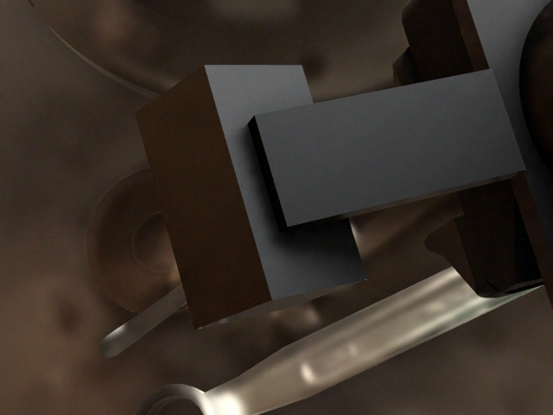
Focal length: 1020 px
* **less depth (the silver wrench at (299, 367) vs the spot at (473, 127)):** the spot at (473, 127)
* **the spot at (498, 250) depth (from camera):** 0.223 meters
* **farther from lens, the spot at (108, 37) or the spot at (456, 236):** the spot at (108, 37)
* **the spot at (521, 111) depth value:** 0.208 meters
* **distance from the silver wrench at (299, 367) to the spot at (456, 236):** 0.087 meters
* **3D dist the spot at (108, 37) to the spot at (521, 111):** 0.167 meters
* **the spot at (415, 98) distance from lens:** 0.184 meters
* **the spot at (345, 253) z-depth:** 0.184 meters
